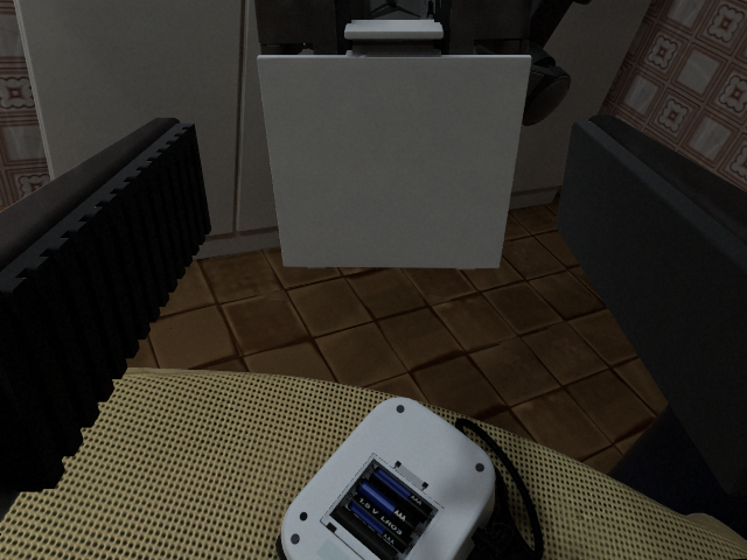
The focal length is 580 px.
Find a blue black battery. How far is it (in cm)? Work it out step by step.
Pixel: (379, 503)
Endpoints: (359, 483), (416, 530)
Apparent size = sqrt((416 - 359)**2 + (530 - 483)**2) = 74 px
Actual size ~ 4.4 cm
Distance = focal length * actual size / apparent size = 580 * 4.4 / 74 = 34.5 cm
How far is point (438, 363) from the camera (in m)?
1.621
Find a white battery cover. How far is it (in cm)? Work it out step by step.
Pixel: (364, 141)
Endpoints: (267, 143), (518, 145)
Apparent size = sqrt((518 - 267)**2 + (145 - 143)**2) = 251 px
Actual size ~ 5.4 cm
Distance = focal length * actual size / apparent size = 580 * 5.4 / 251 = 12.5 cm
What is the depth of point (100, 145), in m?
1.360
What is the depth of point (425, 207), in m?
0.134
